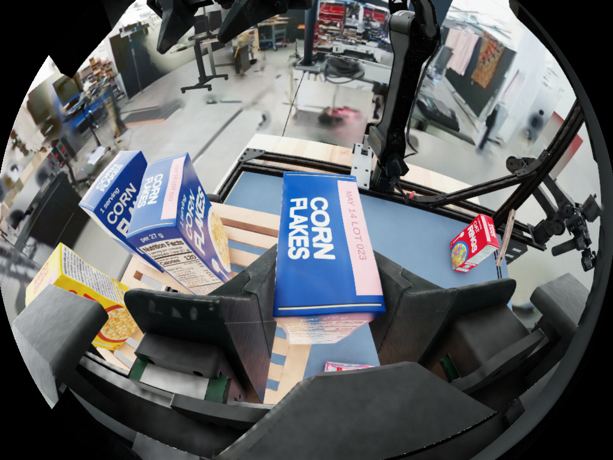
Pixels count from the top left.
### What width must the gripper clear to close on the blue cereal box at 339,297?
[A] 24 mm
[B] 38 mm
B

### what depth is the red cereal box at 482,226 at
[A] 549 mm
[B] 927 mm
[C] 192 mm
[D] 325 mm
D

